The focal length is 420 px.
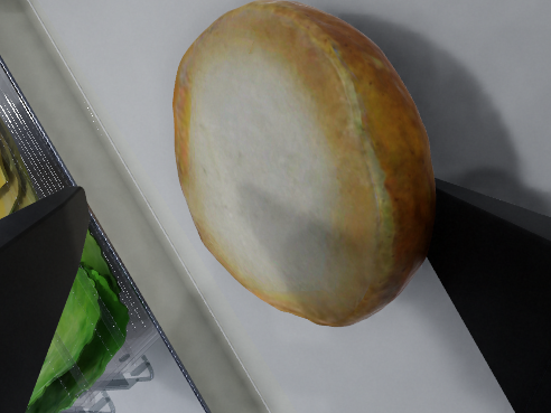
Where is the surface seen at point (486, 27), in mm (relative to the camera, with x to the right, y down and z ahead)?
(51, -44, 106)

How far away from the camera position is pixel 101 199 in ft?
0.662

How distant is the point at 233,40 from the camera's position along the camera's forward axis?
11.3 cm

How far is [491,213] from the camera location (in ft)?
0.293

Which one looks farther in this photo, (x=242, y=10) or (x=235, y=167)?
(x=235, y=167)

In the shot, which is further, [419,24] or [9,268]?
[419,24]

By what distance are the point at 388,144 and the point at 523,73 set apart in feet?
0.142

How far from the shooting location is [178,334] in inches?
8.27

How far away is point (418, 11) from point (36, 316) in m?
0.116

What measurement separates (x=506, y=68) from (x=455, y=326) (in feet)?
0.268

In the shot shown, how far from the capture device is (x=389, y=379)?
0.562 feet

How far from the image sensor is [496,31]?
106mm

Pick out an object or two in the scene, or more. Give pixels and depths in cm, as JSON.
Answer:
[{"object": "plain hamburger bun", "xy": [271, 206], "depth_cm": 12.3}]

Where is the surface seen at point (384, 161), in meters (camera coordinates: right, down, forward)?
(0.022, -0.010, 0.091)

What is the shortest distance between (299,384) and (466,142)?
13.6 cm

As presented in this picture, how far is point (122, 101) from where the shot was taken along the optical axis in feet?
0.626

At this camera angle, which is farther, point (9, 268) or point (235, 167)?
point (235, 167)

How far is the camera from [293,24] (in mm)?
96
